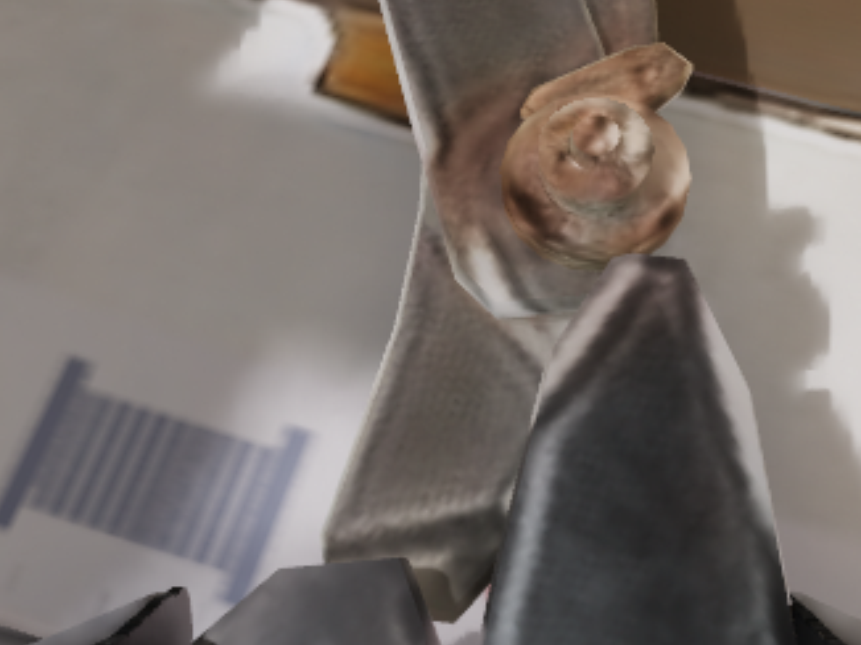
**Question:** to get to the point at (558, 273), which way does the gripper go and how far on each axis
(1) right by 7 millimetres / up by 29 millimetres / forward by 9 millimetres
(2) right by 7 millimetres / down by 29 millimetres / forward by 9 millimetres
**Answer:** 1

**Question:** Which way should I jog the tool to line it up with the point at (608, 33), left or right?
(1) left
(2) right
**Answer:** 2

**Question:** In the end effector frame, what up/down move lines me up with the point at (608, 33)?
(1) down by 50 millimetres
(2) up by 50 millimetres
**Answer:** 2

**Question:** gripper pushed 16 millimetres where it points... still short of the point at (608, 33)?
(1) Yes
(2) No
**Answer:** 1

